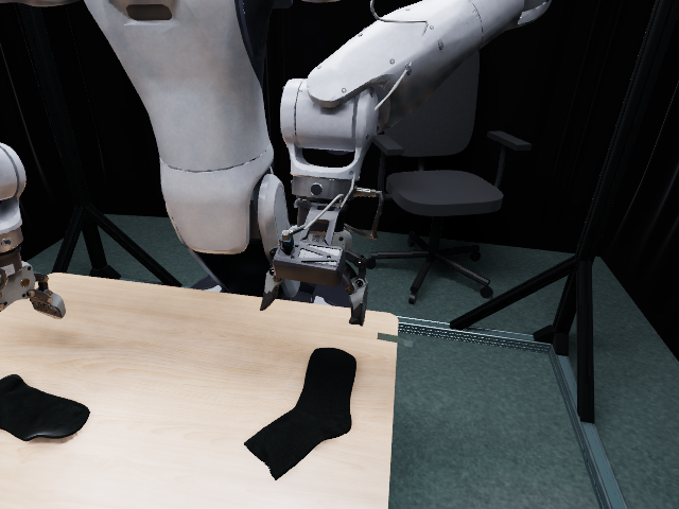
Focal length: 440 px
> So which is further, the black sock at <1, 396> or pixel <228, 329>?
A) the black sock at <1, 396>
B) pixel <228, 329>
B) pixel <228, 329>
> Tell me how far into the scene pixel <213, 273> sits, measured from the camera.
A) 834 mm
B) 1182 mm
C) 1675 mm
B) 1182 mm
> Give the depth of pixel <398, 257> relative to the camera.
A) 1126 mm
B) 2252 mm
B) 2252 mm
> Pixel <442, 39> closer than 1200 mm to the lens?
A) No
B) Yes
B) Yes
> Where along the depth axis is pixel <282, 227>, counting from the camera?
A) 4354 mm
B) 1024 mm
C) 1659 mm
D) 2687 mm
B) 1024 mm
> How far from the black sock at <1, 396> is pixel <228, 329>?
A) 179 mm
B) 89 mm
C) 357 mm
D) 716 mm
C) 357 mm
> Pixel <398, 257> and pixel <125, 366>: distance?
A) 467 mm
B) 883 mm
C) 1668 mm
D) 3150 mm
C) 1668 mm
